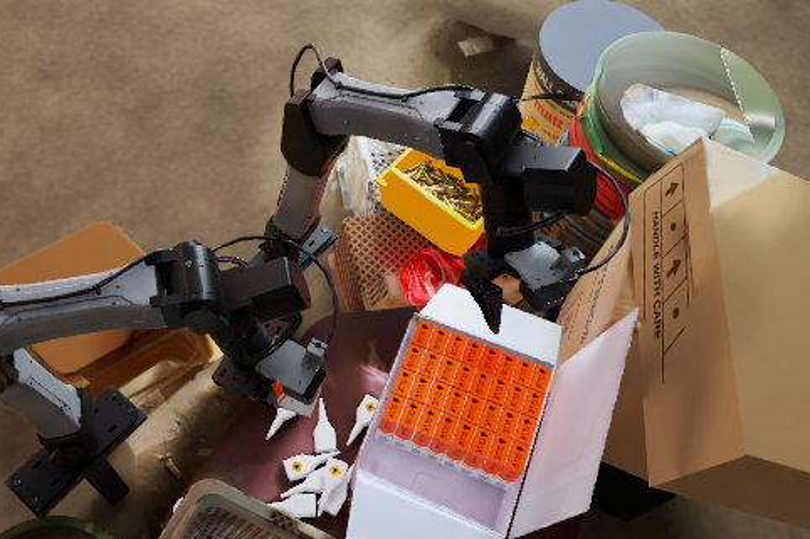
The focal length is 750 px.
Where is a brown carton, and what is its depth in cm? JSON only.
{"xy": [740, 326], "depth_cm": 78.0}
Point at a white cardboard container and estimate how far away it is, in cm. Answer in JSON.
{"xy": [427, 536], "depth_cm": 90.9}
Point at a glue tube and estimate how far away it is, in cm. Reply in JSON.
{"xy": [326, 444], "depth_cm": 116.7}
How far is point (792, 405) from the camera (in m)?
0.758
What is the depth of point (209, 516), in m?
1.031
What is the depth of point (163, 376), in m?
1.494
